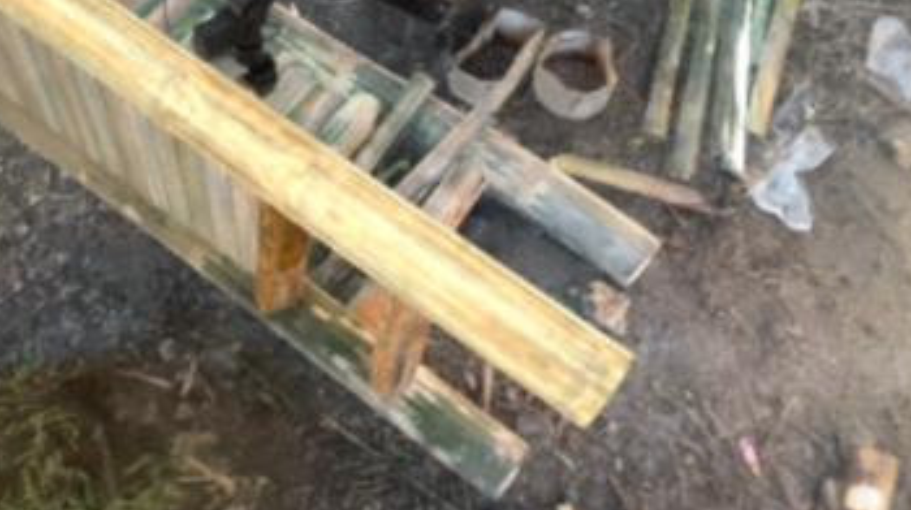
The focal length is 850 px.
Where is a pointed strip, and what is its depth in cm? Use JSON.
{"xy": [566, 162], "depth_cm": 180.6}
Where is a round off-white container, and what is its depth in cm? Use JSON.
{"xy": [586, 102], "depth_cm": 178.4}
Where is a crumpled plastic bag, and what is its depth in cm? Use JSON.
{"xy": [774, 191], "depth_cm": 175.0}
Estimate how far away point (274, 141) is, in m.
1.097
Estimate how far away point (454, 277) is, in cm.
102.3
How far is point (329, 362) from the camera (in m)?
1.496
